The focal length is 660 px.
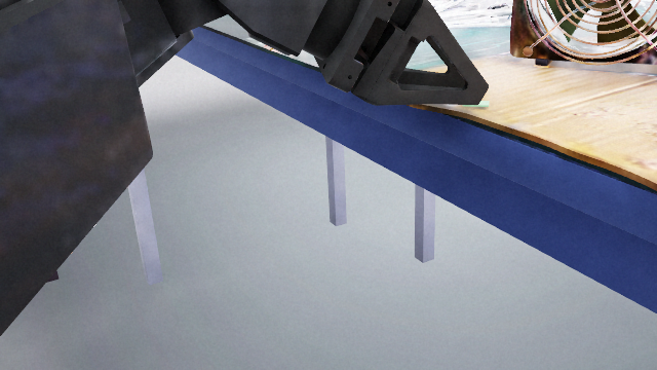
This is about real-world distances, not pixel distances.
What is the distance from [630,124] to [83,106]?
1.024ft

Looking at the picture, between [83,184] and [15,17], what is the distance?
0.194ft

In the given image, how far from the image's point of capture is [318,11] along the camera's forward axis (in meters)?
0.366

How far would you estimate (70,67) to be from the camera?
0.215m

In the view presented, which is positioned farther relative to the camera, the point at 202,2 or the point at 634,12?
the point at 634,12

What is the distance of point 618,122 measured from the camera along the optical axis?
39.5 cm

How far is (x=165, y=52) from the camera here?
361 millimetres

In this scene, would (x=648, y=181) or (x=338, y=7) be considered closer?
(x=648, y=181)

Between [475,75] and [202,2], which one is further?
[475,75]

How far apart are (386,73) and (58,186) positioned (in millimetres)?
221

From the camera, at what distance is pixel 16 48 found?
18.9 centimetres

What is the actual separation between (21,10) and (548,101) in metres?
0.343

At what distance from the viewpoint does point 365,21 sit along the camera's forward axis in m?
0.358

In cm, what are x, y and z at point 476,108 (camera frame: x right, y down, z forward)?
(9.8, -5.0, 43.3)

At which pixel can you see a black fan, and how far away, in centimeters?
[538,44], 52.1 centimeters

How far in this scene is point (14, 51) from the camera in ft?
0.617

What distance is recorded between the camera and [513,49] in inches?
20.99

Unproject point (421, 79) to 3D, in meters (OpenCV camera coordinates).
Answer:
(0.063, -0.072, 0.447)
